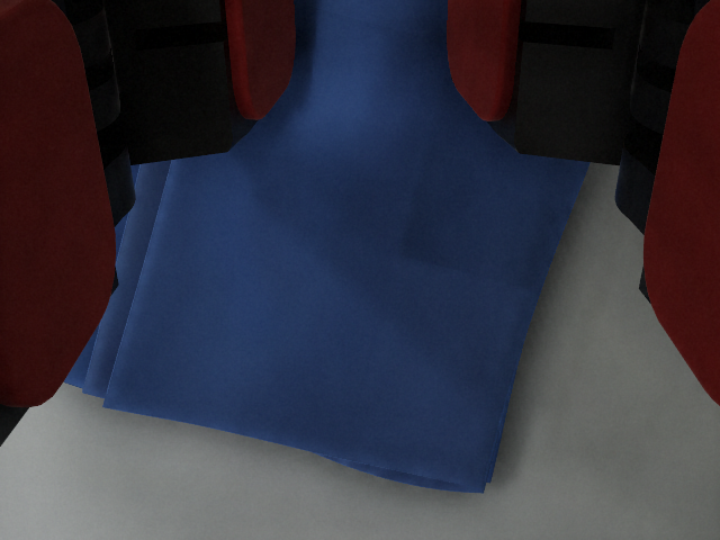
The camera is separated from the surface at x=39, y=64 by 74 mm.
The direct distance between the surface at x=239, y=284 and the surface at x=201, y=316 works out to 10 mm.
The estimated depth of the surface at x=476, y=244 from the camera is 171 mm.
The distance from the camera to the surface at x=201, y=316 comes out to 173 mm.
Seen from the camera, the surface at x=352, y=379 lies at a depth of 173 mm.
